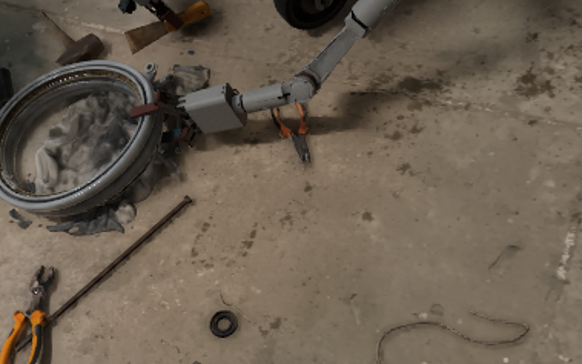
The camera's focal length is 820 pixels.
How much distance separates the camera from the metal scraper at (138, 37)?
1.71 metres
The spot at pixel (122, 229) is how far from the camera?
1.52 metres
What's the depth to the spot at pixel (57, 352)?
1.41 metres
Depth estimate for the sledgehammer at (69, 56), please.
1.73 metres
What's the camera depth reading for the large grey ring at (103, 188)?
1.48 metres
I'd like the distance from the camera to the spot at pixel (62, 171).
1.59 metres
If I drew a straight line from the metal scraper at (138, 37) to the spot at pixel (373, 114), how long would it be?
0.51 metres
